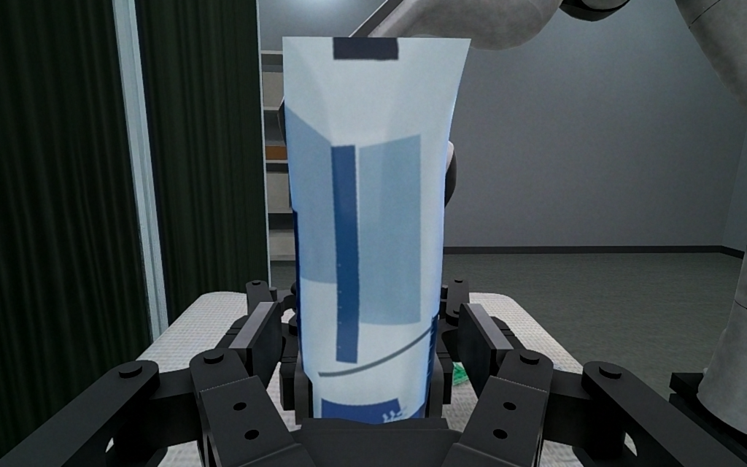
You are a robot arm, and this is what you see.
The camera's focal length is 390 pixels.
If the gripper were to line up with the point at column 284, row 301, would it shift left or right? Left
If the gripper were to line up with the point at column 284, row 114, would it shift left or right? Left
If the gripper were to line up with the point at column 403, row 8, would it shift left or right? Right
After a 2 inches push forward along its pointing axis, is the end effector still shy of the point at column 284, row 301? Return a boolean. True
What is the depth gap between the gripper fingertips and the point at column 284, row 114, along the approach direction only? About 22.8 centimeters
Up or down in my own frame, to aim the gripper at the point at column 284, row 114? Up
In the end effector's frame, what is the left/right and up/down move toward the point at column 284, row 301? 5.0 centimeters left and 2.3 centimeters down
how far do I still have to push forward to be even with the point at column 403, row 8 About 26.8 centimeters
